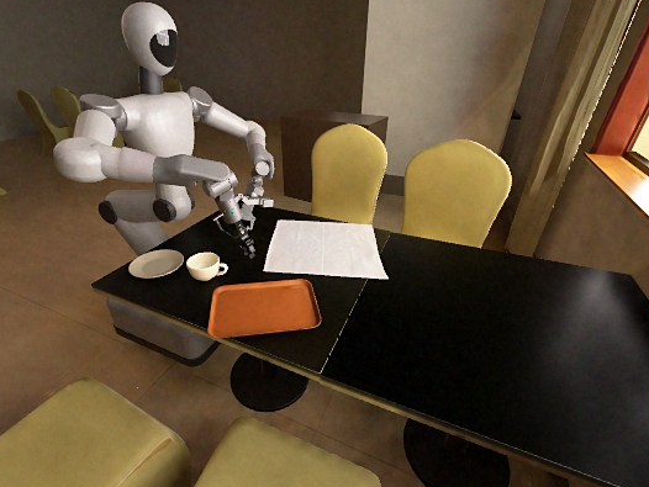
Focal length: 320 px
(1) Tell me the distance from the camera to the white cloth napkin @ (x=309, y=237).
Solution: about 4.3 feet
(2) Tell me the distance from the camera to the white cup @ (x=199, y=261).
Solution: about 3.5 feet
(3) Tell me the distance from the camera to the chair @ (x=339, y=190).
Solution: about 6.3 feet
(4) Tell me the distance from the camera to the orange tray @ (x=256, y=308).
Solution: about 3.1 feet
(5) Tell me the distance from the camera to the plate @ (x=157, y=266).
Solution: about 3.6 feet
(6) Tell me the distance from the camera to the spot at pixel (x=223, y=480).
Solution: about 2.6 feet
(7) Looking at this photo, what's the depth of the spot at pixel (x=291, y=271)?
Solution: about 3.6 feet
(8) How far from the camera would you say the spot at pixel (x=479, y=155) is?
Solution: about 4.9 feet
